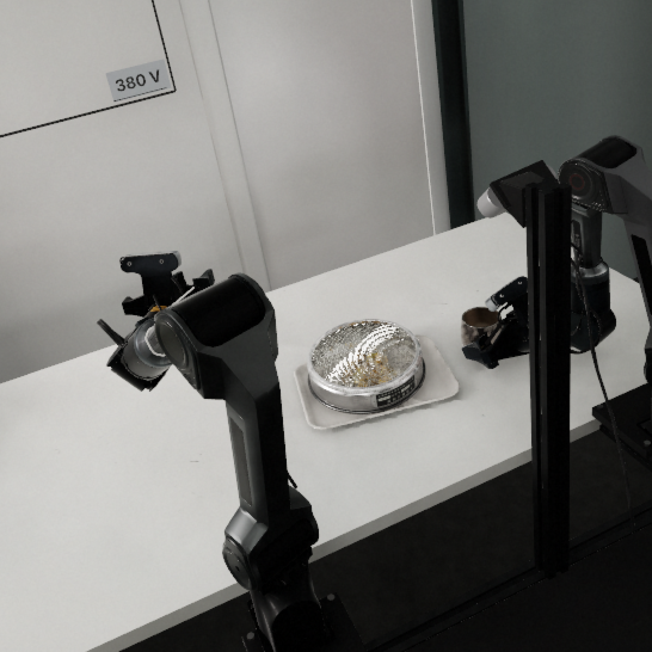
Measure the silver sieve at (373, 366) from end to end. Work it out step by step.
Physical size: about 20.7 cm
Edge pixels: (307, 366), (426, 366)
Size in pixels = 426 - 307 = 119 px
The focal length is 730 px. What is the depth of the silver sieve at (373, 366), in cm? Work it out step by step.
Depth = focal length * physical size / size in pixels = 730 * 20.7 / 119 = 127.0 cm
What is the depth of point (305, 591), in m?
0.794
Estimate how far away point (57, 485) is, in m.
1.155
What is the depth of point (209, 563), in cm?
97.5
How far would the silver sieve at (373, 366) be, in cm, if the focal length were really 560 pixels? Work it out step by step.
Depth = focal length * physical size / size in pixels = 560 * 20.7 / 119 = 97.4 cm
